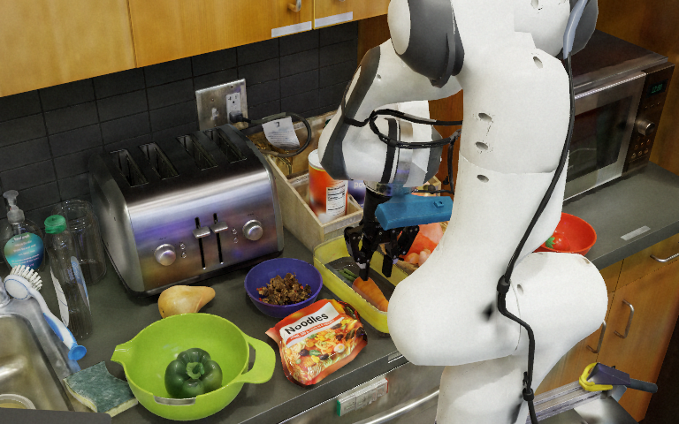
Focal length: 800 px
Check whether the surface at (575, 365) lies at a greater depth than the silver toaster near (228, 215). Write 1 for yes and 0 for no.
1

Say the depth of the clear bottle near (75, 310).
1.3 m from the camera.

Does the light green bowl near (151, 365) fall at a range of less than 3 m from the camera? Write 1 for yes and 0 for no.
1

